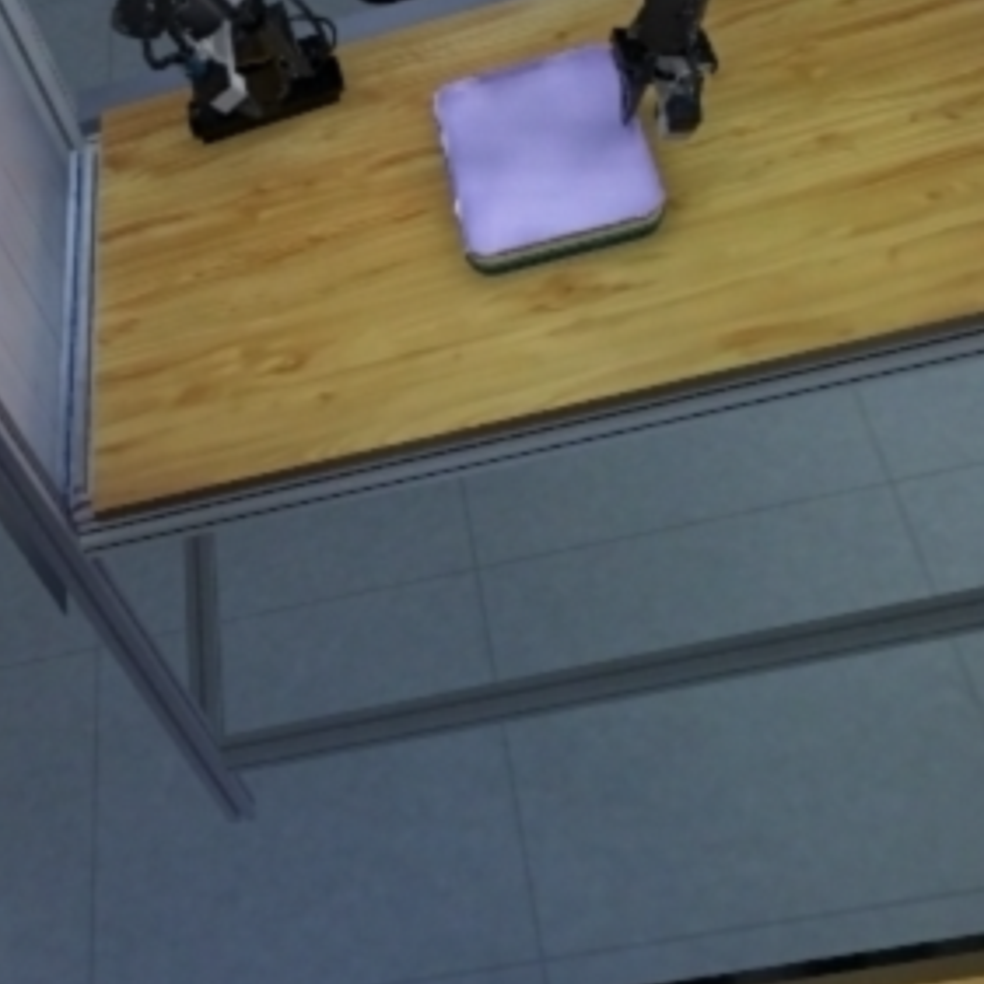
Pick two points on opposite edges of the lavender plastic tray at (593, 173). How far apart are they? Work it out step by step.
Physical size ≈ 21.6 cm
Opposite edges: (448, 175), (640, 125)
Size in the image = sqrt((640 - 448)^2 + (175 - 125)^2) = 198 px
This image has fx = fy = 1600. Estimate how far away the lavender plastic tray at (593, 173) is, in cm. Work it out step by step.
Depth = focal length * physical size / size in the image = 1600 * 21.6 / 198 = 174.5 cm
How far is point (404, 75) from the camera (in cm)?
198.5
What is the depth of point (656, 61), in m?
1.652
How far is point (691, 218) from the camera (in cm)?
169.6
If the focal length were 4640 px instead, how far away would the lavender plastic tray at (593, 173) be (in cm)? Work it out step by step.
Depth = focal length * physical size / size in the image = 4640 * 21.6 / 198 = 506.2 cm
